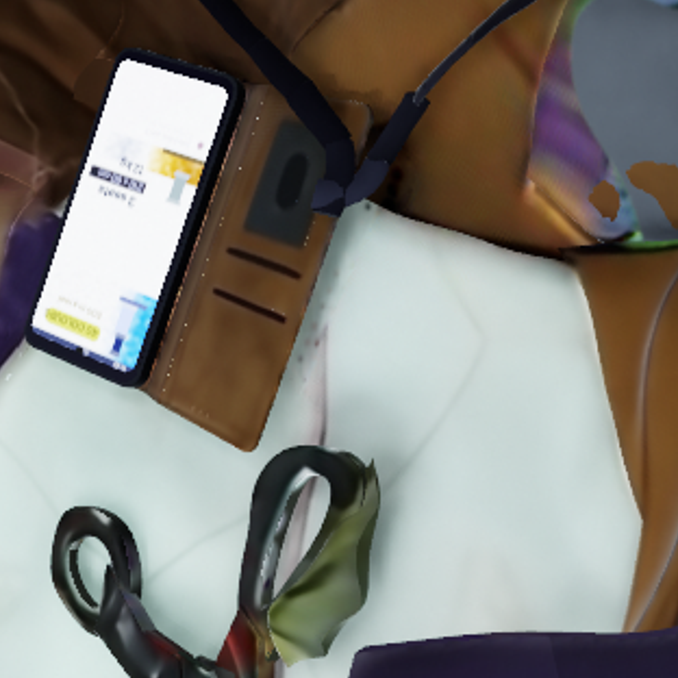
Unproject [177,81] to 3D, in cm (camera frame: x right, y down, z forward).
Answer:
(-8.1, -13.0, 54.8)

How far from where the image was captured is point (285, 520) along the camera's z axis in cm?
47.9

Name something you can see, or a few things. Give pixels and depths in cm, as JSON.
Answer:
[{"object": "smartphone", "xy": [155, 255], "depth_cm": 54.4}, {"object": "black scissors", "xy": [285, 629], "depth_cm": 45.5}]

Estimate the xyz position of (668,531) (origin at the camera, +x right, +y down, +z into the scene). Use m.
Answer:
(0.113, 0.066, 0.367)

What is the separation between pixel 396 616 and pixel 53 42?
0.346 meters

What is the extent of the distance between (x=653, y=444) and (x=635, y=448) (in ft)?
0.051

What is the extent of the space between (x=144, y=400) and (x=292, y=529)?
0.119 metres

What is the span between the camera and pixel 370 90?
0.484m

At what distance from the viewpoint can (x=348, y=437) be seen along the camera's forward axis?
19.37 inches

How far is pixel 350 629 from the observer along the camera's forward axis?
470 mm

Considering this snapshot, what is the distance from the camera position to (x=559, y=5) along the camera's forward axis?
412mm

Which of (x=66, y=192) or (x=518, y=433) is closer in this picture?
(x=518, y=433)

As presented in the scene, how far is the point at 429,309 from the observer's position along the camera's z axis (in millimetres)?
469

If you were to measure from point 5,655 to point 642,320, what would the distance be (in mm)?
395

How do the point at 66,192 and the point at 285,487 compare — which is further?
the point at 66,192

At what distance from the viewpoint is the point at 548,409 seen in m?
0.443

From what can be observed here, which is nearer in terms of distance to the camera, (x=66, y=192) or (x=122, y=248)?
(x=122, y=248)

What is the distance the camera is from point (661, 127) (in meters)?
0.405
